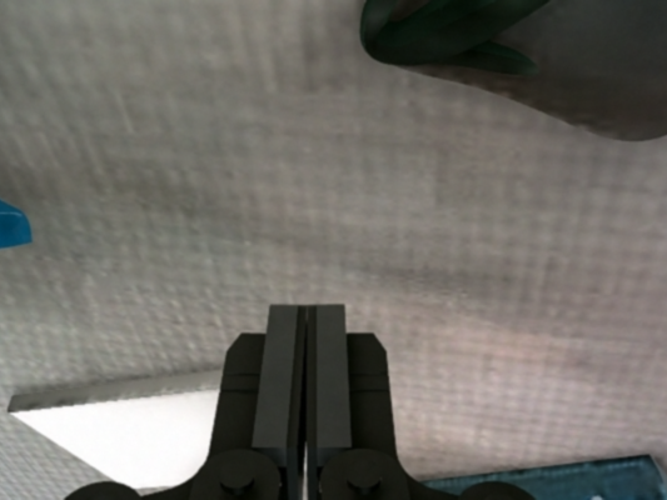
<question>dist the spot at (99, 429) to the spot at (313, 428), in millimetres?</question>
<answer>Roughly 343mm</answer>
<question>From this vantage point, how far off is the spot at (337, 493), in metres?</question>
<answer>Roughly 0.12m</answer>
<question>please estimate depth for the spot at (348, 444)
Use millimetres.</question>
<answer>Roughly 131mm</answer>
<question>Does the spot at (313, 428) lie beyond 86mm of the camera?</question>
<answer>Yes</answer>
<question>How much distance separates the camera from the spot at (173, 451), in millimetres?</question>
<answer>Roughly 464mm</answer>
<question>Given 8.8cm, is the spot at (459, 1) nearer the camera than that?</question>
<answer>No</answer>
